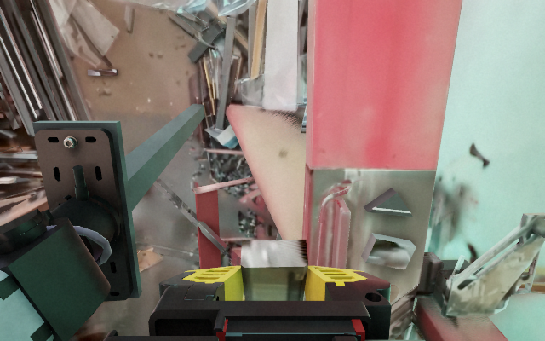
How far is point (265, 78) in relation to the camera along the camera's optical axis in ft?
3.532

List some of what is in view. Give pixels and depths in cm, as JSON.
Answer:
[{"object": "white strip", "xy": [280, 17], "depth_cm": 100.7}, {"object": "grey wedge", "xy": [380, 203], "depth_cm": 37.8}]

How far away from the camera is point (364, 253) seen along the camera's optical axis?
406 millimetres

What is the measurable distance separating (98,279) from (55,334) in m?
0.047

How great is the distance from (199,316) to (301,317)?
1.29 inches

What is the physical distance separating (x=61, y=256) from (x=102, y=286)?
4.3 centimetres

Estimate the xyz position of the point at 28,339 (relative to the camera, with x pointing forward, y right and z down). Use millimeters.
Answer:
(208, -152, 105)

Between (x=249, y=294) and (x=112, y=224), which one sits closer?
(x=249, y=294)

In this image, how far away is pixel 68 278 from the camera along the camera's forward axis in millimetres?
238

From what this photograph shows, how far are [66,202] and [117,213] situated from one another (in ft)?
0.155

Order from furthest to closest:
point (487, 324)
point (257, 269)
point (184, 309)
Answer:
point (487, 324) > point (257, 269) > point (184, 309)

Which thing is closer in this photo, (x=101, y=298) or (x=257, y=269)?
(x=257, y=269)

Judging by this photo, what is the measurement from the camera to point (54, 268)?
9.06 inches

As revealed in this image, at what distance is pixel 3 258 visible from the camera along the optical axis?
22.2cm

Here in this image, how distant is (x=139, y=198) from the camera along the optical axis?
46.3 centimetres

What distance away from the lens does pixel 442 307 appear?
0.423 meters

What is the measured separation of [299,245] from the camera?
181 millimetres

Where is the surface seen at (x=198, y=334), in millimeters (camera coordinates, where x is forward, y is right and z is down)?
(112, -25, 55)
